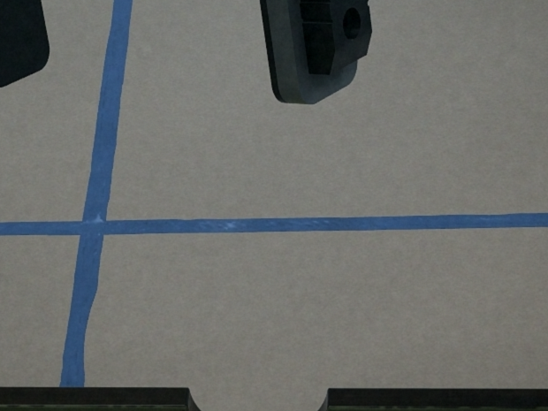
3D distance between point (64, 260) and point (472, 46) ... 25.4 centimetres
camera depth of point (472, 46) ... 94.6 centimetres
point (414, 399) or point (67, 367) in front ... Point (414, 399)
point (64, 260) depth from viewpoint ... 80.7 centimetres
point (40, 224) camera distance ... 82.8 centimetres
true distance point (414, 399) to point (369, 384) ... 17.3 centimetres
